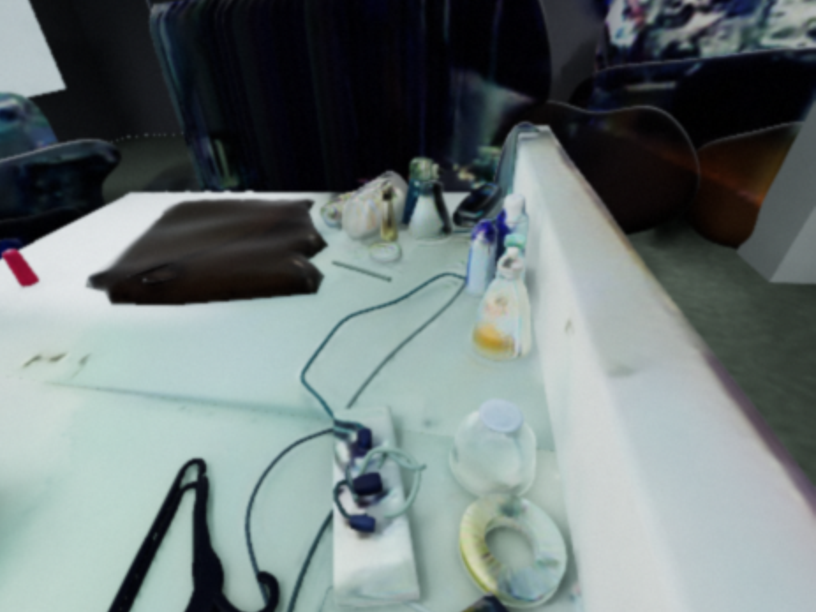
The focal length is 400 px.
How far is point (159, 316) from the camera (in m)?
0.966
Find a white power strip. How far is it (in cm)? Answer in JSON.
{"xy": [360, 549], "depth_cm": 46.4}
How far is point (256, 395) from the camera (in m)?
0.722
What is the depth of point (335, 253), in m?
1.165
